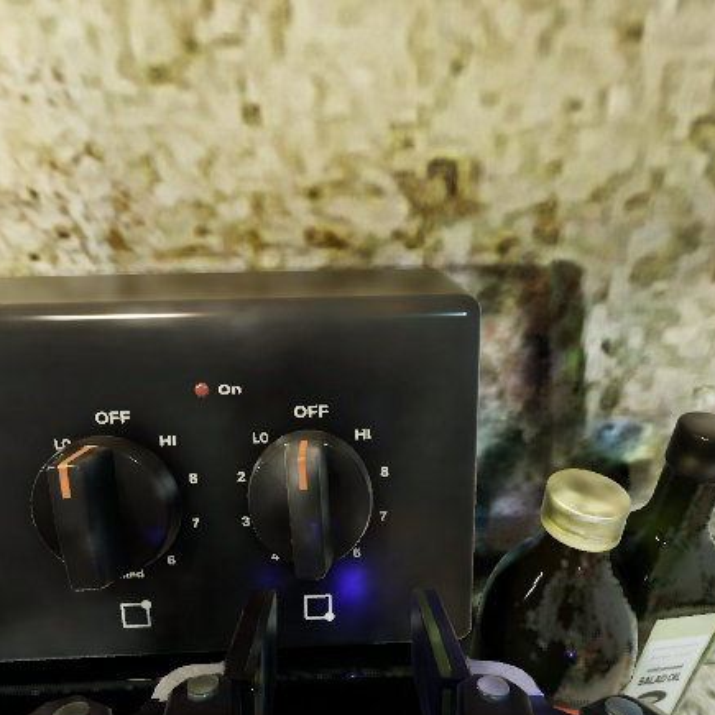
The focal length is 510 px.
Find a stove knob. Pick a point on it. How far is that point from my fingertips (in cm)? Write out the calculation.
Where the fingertips would meet: at (346, 624), depth: about 13.0 cm
Stove knob: at (309, 500), depth: about 16.7 cm
Forward = object depth - fingertip depth = 16.7 - 13.0 = 3.7 cm
Right of the fingertips: about -1.1 cm
Down from the fingertips: about -2.4 cm
Straight-line distance = sqrt(forward^2 + right^2 + down^2) = sqrt(3.7^2 + (-1.1)^2 + (-2.4)^2) = 4.5 cm
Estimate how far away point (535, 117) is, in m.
0.224
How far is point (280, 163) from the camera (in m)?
0.228
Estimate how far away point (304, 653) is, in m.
0.277
